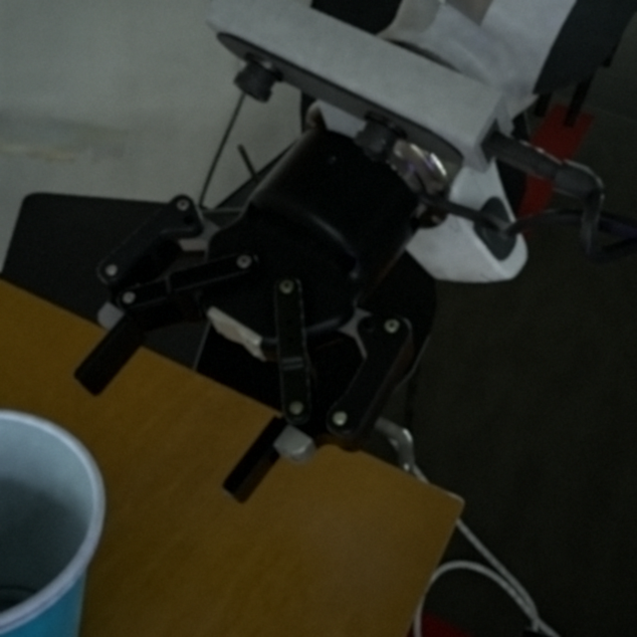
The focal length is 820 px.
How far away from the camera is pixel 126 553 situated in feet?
1.412

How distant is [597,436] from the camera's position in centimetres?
159.3

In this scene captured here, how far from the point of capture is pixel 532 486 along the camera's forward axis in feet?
4.833

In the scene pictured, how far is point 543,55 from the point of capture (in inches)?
14.07

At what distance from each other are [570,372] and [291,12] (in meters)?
1.511

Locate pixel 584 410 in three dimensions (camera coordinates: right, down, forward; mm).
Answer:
(531, 183, 1643)

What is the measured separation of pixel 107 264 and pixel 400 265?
2.616 ft

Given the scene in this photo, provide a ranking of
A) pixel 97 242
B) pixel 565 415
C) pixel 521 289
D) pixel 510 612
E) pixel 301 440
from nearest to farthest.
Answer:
pixel 301 440
pixel 97 242
pixel 510 612
pixel 565 415
pixel 521 289

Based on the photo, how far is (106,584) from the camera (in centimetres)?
41.5

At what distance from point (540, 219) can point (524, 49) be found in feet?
0.296

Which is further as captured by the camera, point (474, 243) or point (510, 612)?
point (510, 612)

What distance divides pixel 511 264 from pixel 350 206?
0.100 m

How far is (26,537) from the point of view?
37.2cm

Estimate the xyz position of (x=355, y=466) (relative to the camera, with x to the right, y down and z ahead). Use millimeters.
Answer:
(23, 89, 498)

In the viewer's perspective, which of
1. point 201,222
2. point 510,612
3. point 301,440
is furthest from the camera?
point 510,612

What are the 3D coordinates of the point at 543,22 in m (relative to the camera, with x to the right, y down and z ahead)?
(0.092, -0.121, 0.337)

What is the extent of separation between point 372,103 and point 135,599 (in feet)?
0.876

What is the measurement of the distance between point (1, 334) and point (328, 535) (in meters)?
0.252

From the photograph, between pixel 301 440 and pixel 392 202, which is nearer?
pixel 301 440

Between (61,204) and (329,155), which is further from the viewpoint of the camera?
(61,204)

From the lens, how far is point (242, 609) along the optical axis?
0.416 meters

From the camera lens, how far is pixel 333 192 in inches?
14.53

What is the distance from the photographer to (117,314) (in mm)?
390
